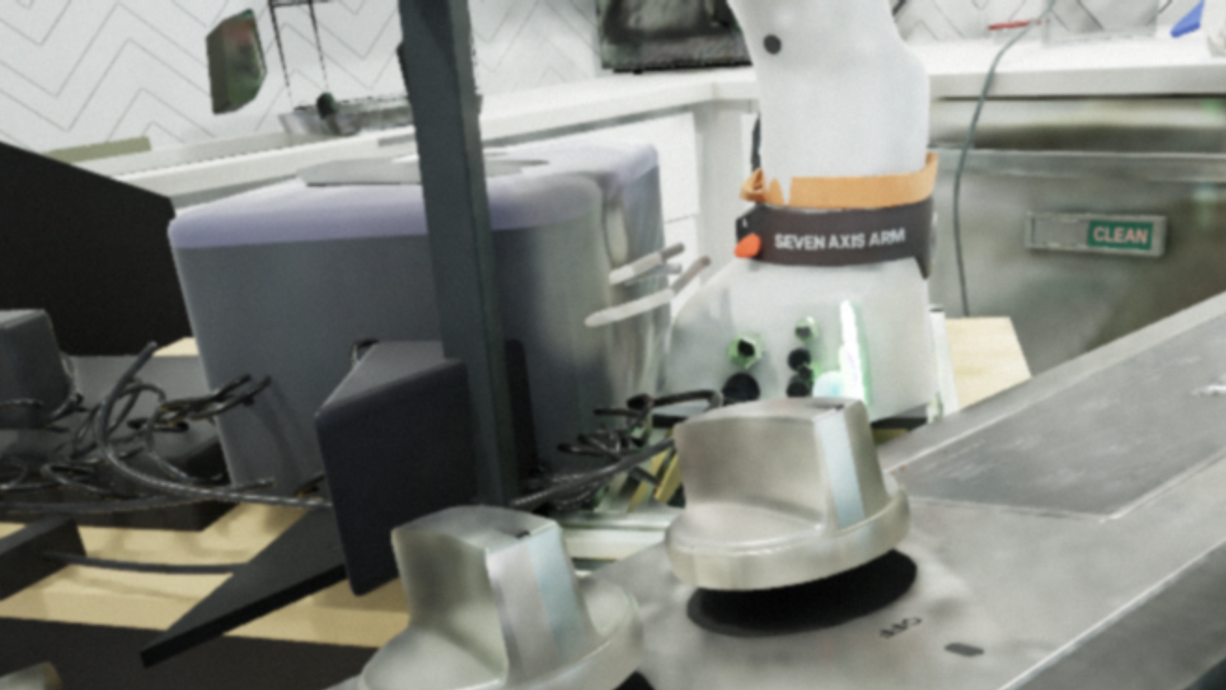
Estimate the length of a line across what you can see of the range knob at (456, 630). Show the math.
Real size ≈ 4.7 cm
Opposite edges: (369, 660), (605, 581)
Size in the image = √((605 − 369)² + (660 − 581)²) = 249 px
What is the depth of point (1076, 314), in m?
1.32
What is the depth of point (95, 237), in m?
1.13
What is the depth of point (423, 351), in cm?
56.4
